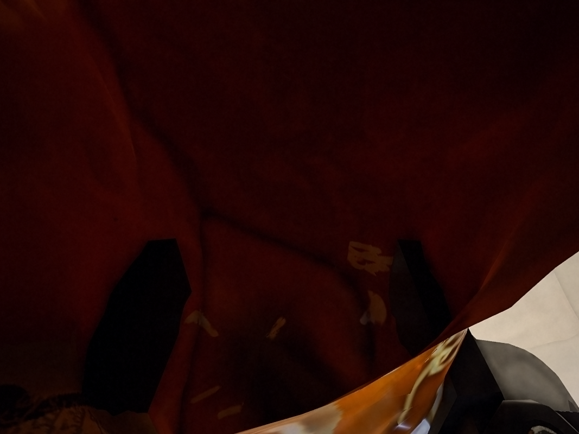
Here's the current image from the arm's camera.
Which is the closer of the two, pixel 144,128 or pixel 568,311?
pixel 144,128
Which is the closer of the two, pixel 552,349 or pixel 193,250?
pixel 193,250
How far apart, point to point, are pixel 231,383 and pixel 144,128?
approximately 72 mm
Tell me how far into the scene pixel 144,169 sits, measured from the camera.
approximately 84 mm
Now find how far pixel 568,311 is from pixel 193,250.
approximately 400 mm
